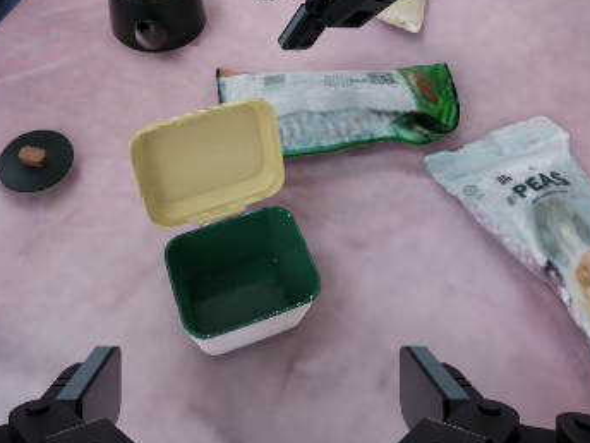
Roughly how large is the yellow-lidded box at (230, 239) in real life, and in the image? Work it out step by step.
Real size ≈ 14.5 cm
Endpoints: (196, 111), (258, 339)
Apparent size = √((258 − 196)² + (339 − 111)²) = 236 px
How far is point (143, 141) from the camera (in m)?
0.319
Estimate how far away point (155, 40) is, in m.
0.487
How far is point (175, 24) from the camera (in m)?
0.497
